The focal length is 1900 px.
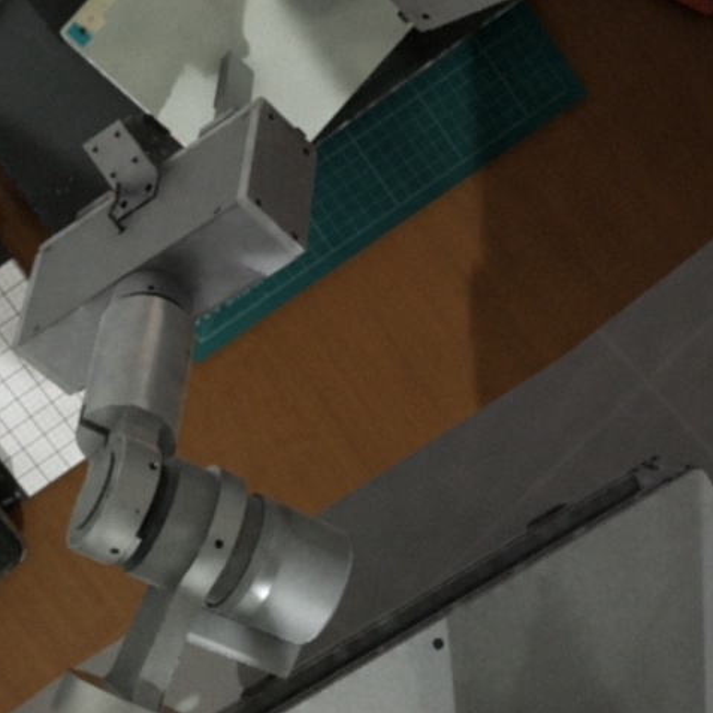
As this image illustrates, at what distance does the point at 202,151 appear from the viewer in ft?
3.157

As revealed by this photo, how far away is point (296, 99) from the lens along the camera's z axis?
107.8 cm

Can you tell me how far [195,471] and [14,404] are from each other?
14.11 inches

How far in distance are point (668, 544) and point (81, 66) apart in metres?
0.654

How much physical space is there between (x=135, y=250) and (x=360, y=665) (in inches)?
26.07

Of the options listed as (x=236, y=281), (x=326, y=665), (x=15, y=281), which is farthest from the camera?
(x=326, y=665)

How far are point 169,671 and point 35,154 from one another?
1.400 feet

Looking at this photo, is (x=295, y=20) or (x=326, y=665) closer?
(x=295, y=20)

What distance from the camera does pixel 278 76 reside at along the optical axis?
107.6 centimetres

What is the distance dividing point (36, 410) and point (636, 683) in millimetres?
597

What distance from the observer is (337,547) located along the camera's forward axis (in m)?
0.864

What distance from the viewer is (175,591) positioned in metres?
0.838

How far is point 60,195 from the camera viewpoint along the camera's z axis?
1159mm

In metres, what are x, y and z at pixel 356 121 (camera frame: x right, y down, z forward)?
(0.000, -0.148, 1.192)

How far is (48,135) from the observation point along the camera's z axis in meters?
1.155

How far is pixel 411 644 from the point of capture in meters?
1.518

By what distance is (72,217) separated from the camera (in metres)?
1.160

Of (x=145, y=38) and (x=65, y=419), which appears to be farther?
(x=65, y=419)

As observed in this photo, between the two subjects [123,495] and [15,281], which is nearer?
[123,495]

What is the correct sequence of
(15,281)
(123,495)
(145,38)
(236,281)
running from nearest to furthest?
1. (123,495)
2. (236,281)
3. (145,38)
4. (15,281)

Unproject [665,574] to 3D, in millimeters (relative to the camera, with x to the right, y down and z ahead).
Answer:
(250, 176, 1532)

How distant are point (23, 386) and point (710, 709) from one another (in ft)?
2.179

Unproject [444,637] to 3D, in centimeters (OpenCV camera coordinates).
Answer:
(7.1, 22.5, 152.0)
